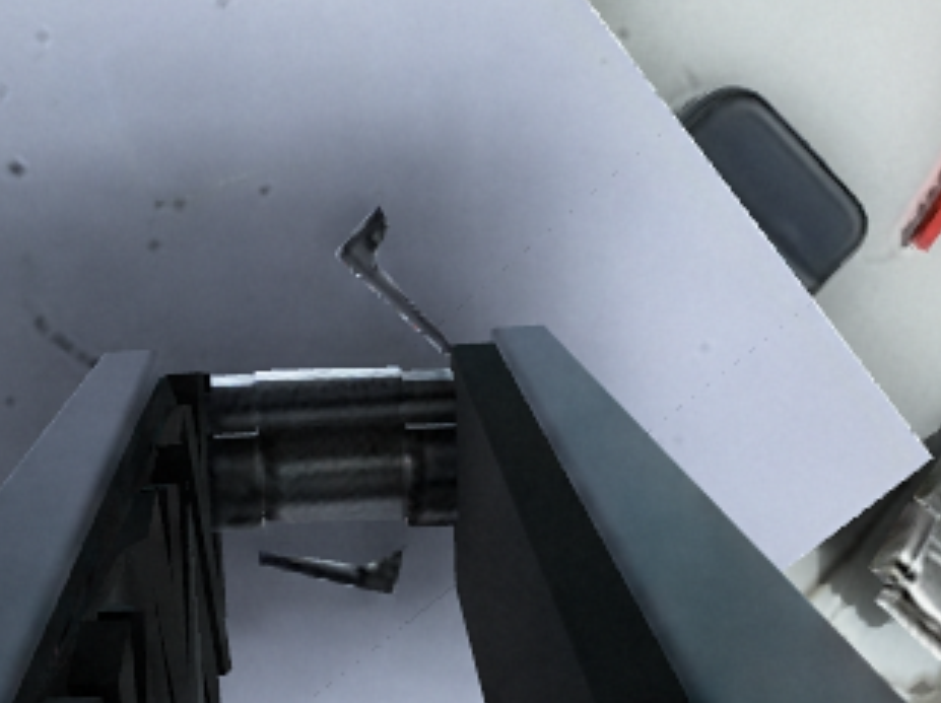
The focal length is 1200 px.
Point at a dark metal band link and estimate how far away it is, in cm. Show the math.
Position in the image: (324, 439)
Edges: (329, 368), (333, 519)
Size in pixels = √((333 - 329)² + (519 - 368)²) = 151 px
Actual size ≈ 1.1 cm
Distance = focal length × actual size / size in pixels = 1200 × 1.1 / 151 = 8.7 cm
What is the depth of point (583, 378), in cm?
7.1
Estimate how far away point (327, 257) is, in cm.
11.8
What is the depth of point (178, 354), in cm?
12.1
